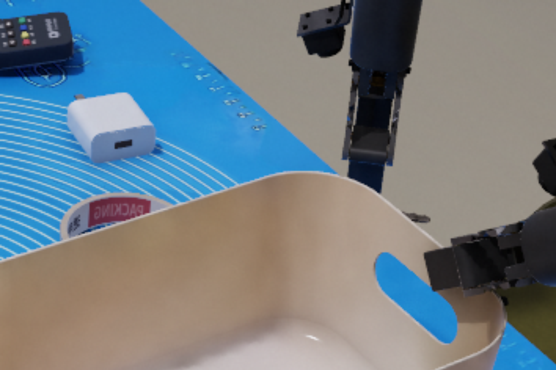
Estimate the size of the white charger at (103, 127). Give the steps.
Real span ≈ 6.1 cm
Opposite edges: (69, 129), (153, 126)
Span in the image = √((153 − 69)² + (129 − 126)²) = 84 px
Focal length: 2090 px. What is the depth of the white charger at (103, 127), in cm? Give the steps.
Distance from the camera = focal length × real span ÷ span in the image = 2090 × 6.1 ÷ 84 = 151.8 cm
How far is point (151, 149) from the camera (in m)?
1.46
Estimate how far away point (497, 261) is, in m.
1.15
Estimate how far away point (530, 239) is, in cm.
107.7
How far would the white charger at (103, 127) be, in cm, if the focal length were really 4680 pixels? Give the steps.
Distance from the camera = focal length × real span ÷ span in the image = 4680 × 6.1 ÷ 84 = 339.9 cm
